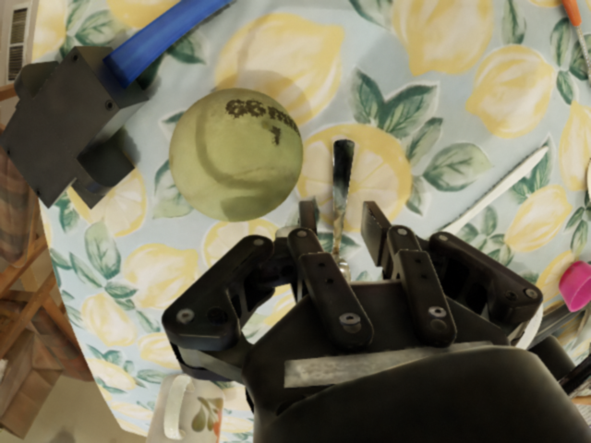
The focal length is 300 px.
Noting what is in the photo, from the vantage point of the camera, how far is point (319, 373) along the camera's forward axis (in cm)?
6.6

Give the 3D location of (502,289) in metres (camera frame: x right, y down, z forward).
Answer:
(0.075, 0.024, 0.090)

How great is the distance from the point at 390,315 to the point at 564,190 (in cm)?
25.0

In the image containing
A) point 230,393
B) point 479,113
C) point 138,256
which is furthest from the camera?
point 230,393

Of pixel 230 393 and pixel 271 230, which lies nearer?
pixel 271 230

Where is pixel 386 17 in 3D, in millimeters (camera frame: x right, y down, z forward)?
(52, -116, 140)

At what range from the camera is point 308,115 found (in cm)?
17.1

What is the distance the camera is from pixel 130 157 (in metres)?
0.18

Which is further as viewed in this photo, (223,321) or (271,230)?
(271,230)

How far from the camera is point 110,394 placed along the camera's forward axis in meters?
0.35

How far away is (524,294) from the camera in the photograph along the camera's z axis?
87 mm

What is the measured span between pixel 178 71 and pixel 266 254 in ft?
0.40

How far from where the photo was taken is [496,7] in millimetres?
129

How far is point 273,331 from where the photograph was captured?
0.08 meters

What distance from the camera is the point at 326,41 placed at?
0.15 metres

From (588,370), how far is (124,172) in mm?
493

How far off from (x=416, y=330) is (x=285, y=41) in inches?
6.07
